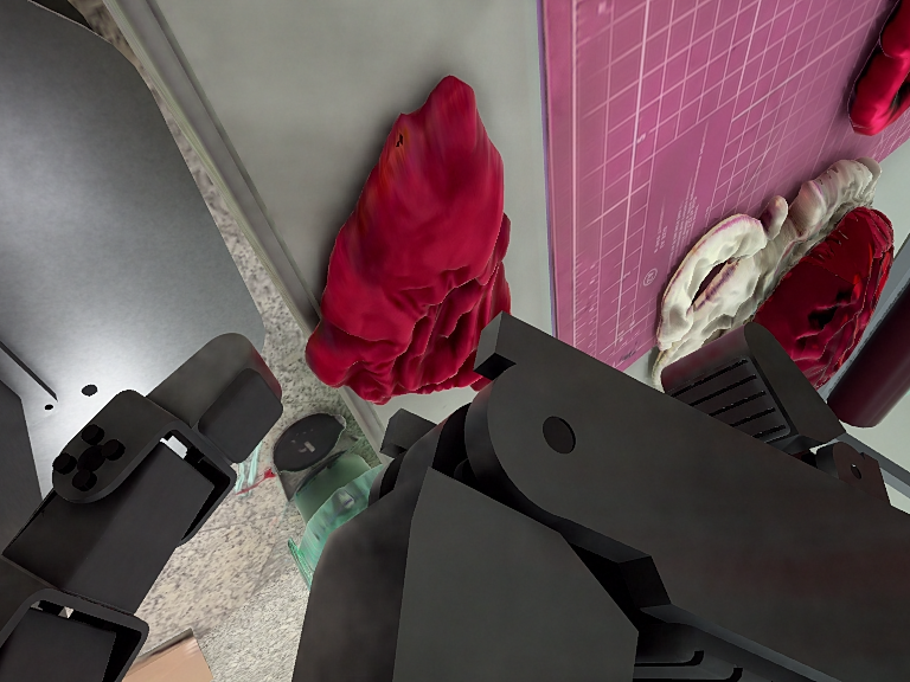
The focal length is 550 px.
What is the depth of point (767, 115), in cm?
25.8
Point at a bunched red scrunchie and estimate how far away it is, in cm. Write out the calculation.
Location: (427, 291)
Endpoints: (385, 403), (476, 99)
Size in pixels = sqrt((476 - 385)^2 + (403 - 99)^2) = 317 px
Actual size ≈ 9.7 cm
Distance from the camera = focal length * actual size / size in pixels = 550 * 9.7 / 317 = 16.8 cm
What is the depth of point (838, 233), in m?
0.320
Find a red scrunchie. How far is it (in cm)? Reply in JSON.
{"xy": [902, 70], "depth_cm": 26.8}
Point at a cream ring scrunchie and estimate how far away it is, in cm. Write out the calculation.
Location: (731, 237)
Endpoints: (658, 323), (777, 195)
Size in pixels = sqrt((777 - 658)^2 + (323 - 195)^2) = 175 px
Actual size ≈ 9.7 cm
Distance from the camera = focal length * actual size / size in pixels = 550 * 9.7 / 175 = 30.5 cm
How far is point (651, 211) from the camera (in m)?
0.248
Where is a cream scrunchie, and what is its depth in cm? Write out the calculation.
Location: (857, 175)
Endpoints: (807, 181), (838, 223)
Size in pixels = sqrt((838 - 807)^2 + (223 - 181)^2) = 52 px
Actual size ≈ 3.2 cm
Distance from the camera = focal length * actual size / size in pixels = 550 * 3.2 / 52 = 33.8 cm
